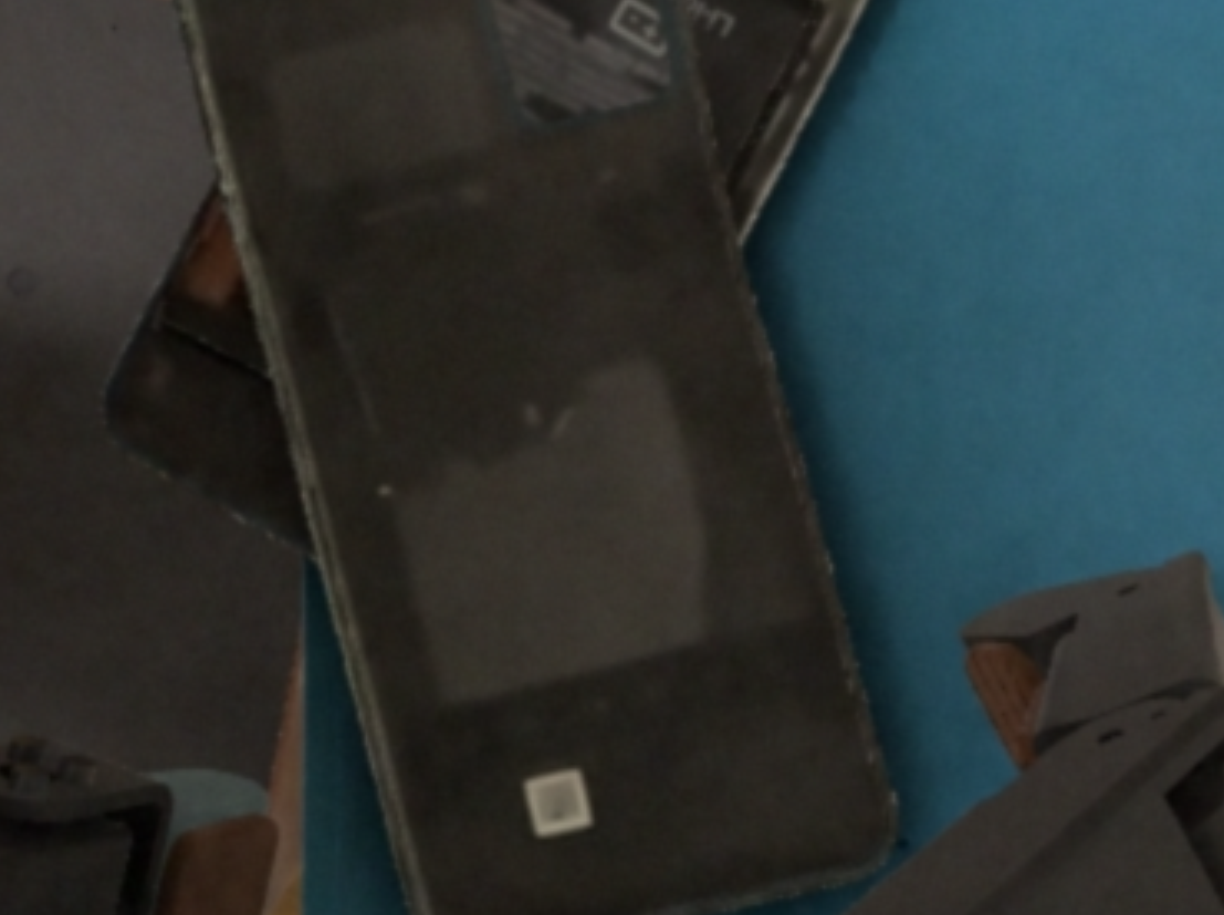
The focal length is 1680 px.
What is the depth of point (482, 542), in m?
0.246
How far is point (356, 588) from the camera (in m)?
0.247
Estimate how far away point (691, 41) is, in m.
0.245
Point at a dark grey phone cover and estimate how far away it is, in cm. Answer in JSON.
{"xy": [416, 280], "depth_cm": 24.8}
